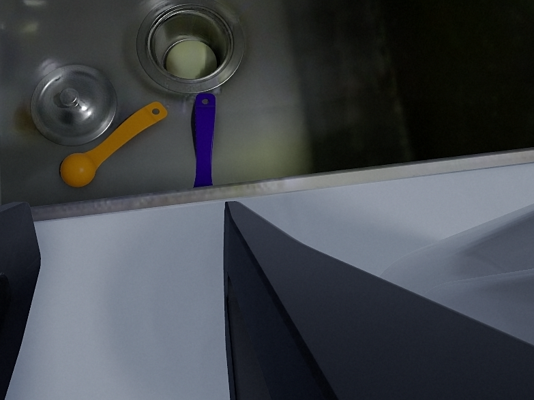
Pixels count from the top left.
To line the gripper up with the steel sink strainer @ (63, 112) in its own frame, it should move 11.1 cm to the left and 9.5 cm down.
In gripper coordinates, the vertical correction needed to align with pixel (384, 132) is 11.2 cm down.
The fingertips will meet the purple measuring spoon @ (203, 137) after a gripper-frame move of 1.3 cm to the right, 11.2 cm down and 31.6 cm forward.
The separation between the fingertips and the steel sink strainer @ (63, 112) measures 36.1 cm.
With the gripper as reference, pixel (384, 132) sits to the right.
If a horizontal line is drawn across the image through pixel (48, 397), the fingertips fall above it.
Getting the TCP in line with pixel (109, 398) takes 2.2 cm to the left and 10.4 cm down.
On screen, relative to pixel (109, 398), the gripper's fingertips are higher.
